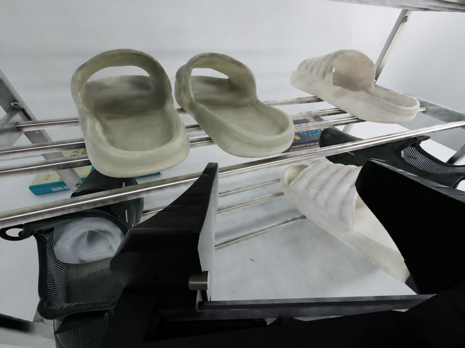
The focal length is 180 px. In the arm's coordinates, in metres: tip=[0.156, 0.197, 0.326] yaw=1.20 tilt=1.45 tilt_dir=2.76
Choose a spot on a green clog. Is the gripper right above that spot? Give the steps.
Green clog: pixel (236, 136)
Going straight down, the gripper lands at: (247, 292)
Error right in the image: about -0.031 m
Error up in the image: about 0.064 m
Image right, in the arm's axes = (cos(yaw), sin(yaw)) = (cos(1.20), sin(1.20)) = (0.362, 0.932)
Image up, in the arm's axes = (-sin(yaw), cos(yaw)) = (-0.932, 0.362)
Move = error right * image right + error up * image up = -0.031 * (0.362, 0.932) + 0.064 * (-0.932, 0.362) = (-0.071, -0.006) m
New position = tip + move = (0.156, 0.197) + (-0.071, -0.006) = (0.085, 0.191) m
Distance to move = sqrt((-0.071)^2 + (-0.006)^2) = 0.071 m
Lined up (within 0.02 m)? 0.071 >= 0.02, so no
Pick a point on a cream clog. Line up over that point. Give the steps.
Cream clog: pixel (342, 88)
Going straight down, the gripper lands at: (247, 292)
Error right in the image: about 0.151 m
Error up in the image: about 0.223 m
Image right, in the arm's axes = (cos(yaw), sin(yaw)) = (cos(1.20), sin(1.20)) = (0.362, 0.932)
Image up, in the arm's axes = (-sin(yaw), cos(yaw)) = (-0.932, 0.362)
Move = error right * image right + error up * image up = 0.151 * (0.362, 0.932) + 0.223 * (-0.932, 0.362) = (-0.153, 0.221) m
New position = tip + move = (0.156, 0.197) + (-0.153, 0.221) = (0.003, 0.418) m
Distance to move = sqrt((-0.153)^2 + 0.221^2) = 0.269 m
Lined up before the move (within 0.02 m)? 0.269 >= 0.02, so no
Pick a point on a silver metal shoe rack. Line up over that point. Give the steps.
Silver metal shoe rack: pixel (459, 120)
Going straight down, the gripper lands at: (247, 292)
Error right in the image: about 0.346 m
Error up in the image: about 0.184 m
Image right, in the arm's axes = (cos(yaw), sin(yaw)) = (cos(1.20), sin(1.20)) = (0.362, 0.932)
Image up, in the arm's axes = (-sin(yaw), cos(yaw)) = (-0.932, 0.362)
Move = error right * image right + error up * image up = 0.346 * (0.362, 0.932) + 0.184 * (-0.932, 0.362) = (-0.046, 0.389) m
New position = tip + move = (0.156, 0.197) + (-0.046, 0.389) = (0.110, 0.586) m
Distance to move = sqrt((-0.046)^2 + 0.389^2) = 0.392 m
Lined up before the move (within 0.02 m)? 0.392 >= 0.02, so no
